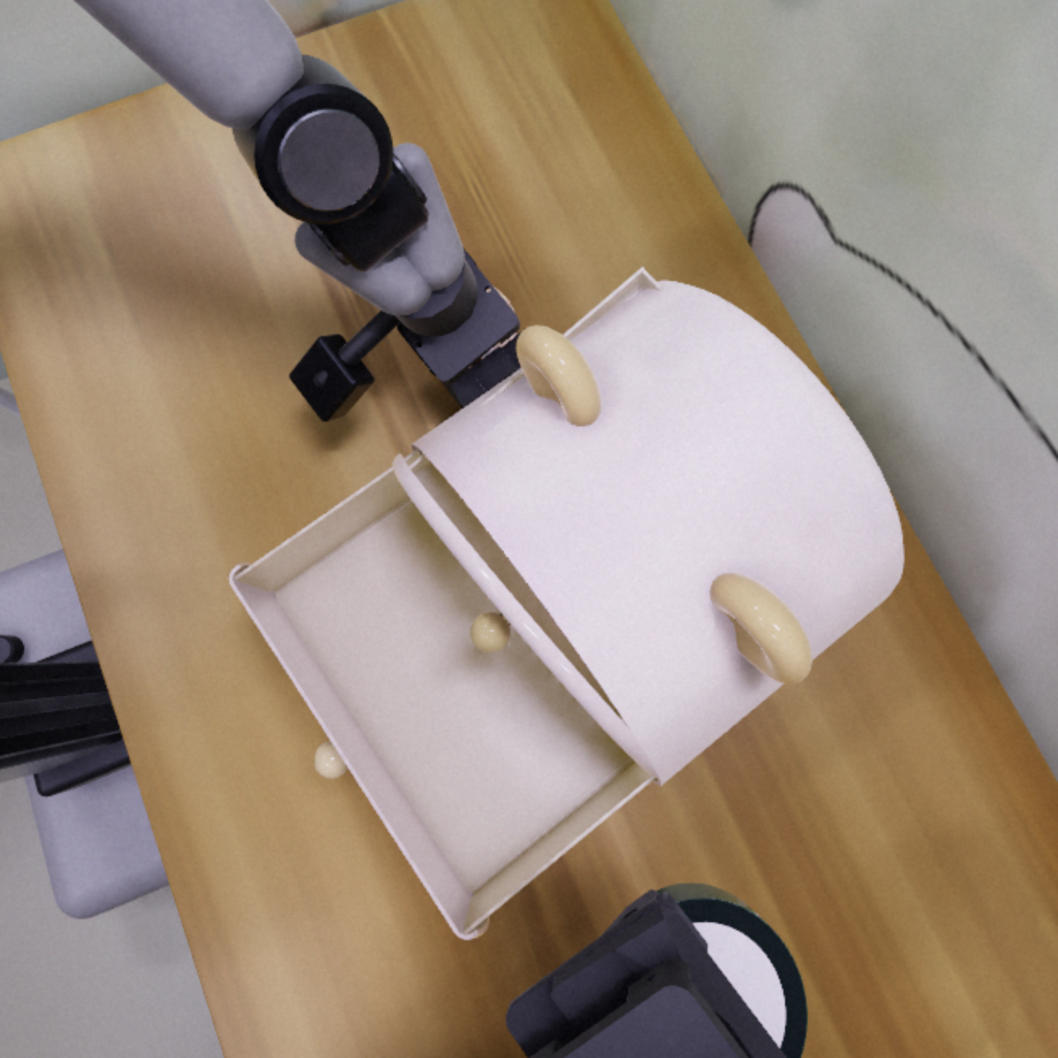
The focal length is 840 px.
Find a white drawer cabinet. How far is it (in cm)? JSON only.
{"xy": [412, 638], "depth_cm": 50.8}
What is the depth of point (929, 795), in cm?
58.2
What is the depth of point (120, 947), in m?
1.21
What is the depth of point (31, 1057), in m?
1.18
